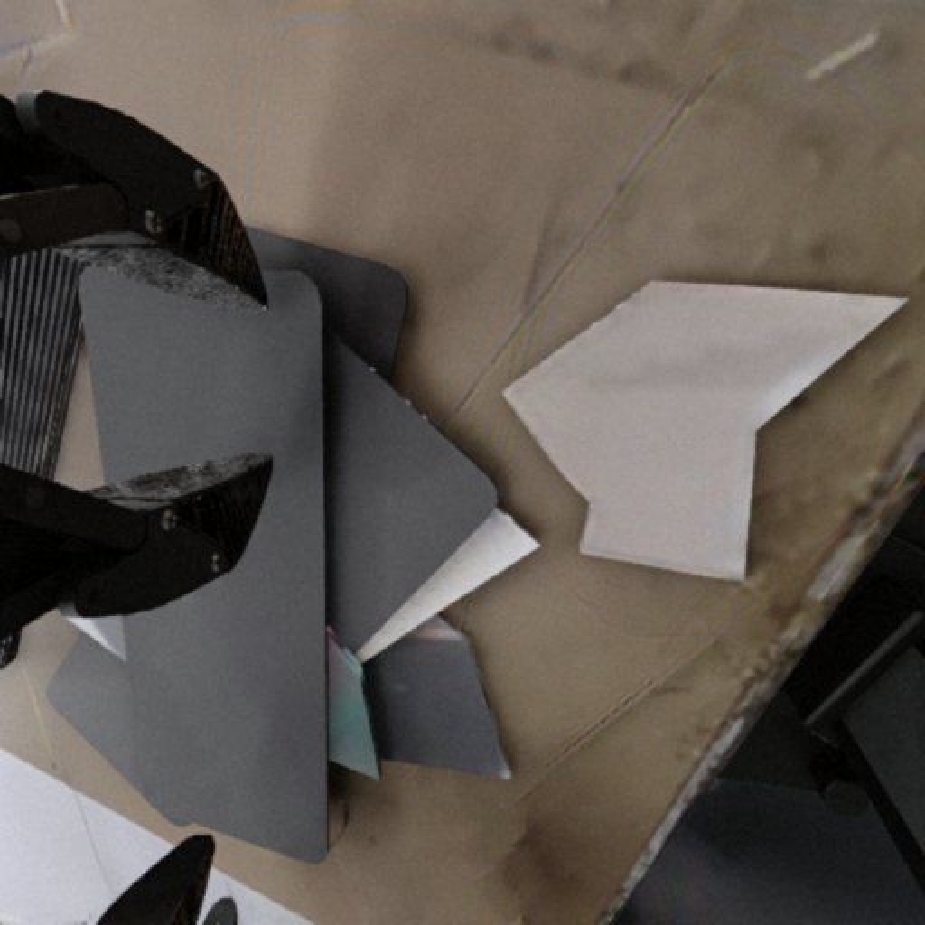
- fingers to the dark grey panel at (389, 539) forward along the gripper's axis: 21 mm
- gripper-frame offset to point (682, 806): 168 mm to the right, 184 mm down, 34 mm forward
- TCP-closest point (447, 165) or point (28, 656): point (447, 165)
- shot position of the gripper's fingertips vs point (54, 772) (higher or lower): higher
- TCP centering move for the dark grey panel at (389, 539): 41 mm to the right, 63 mm down
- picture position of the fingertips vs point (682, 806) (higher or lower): higher
